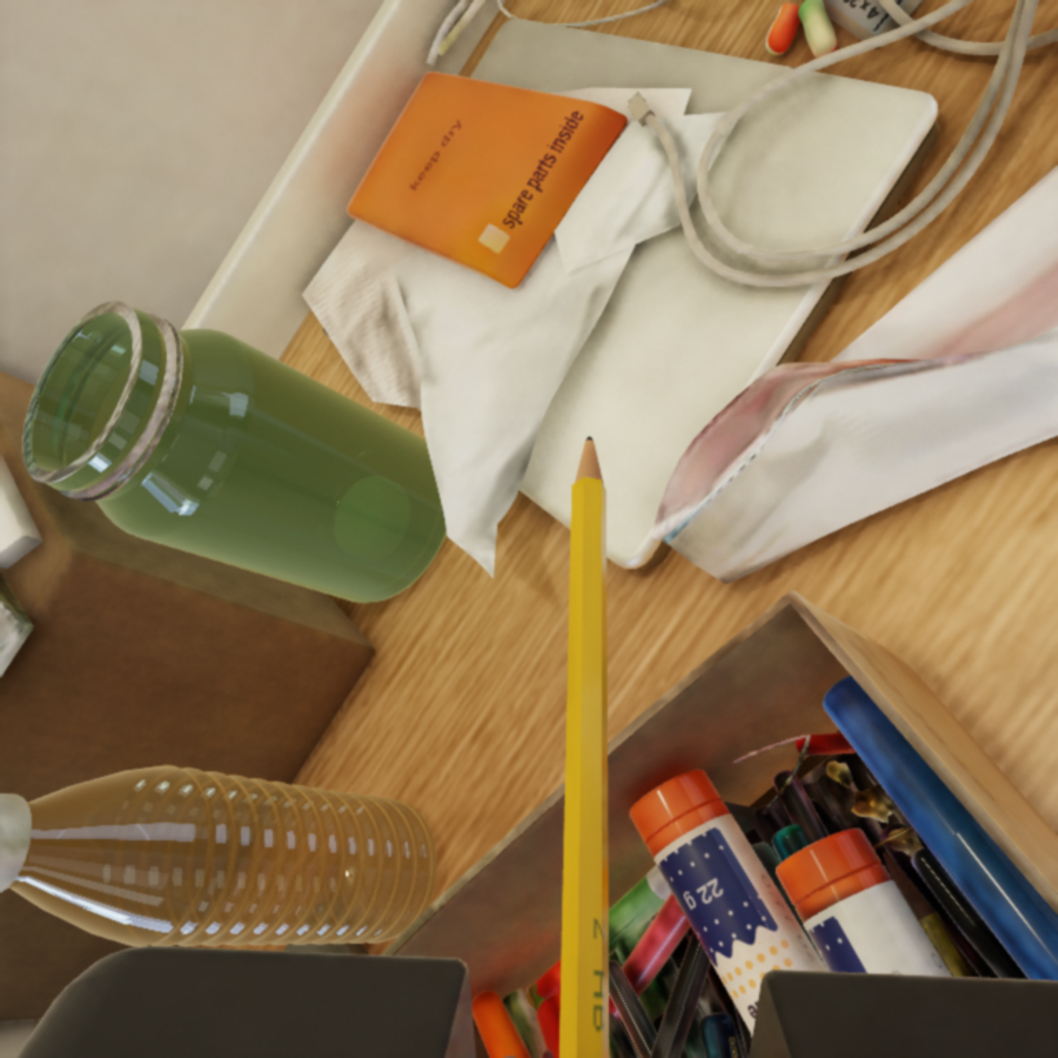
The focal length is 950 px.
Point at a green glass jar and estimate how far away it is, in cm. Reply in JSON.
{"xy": [227, 420], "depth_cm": 35.6}
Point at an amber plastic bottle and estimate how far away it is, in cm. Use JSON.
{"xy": [312, 885], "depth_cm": 34.0}
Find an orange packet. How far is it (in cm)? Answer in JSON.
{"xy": [438, 172], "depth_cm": 50.3}
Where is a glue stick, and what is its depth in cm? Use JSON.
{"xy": [703, 850], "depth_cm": 25.3}
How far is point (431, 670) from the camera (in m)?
0.438
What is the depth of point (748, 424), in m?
0.327
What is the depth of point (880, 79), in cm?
39.4
